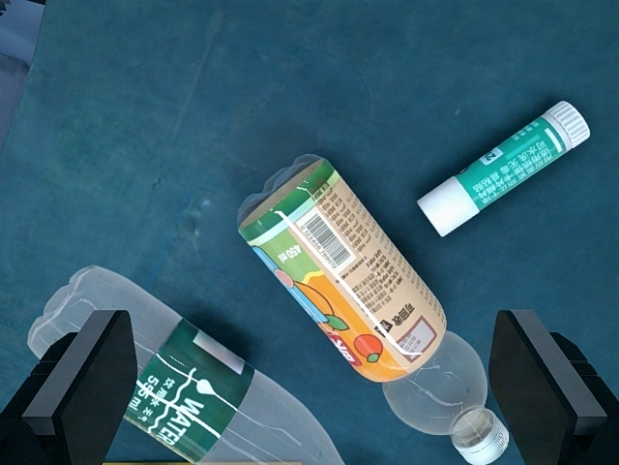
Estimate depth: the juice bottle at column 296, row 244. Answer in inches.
Its depth is about 10.7 inches.
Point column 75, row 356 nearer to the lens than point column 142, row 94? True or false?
True.
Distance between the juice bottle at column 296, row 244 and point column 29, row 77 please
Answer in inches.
Roughly 7.5 inches.
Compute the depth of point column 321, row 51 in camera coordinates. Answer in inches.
The camera is 12.1 inches from point column 321, row 51.
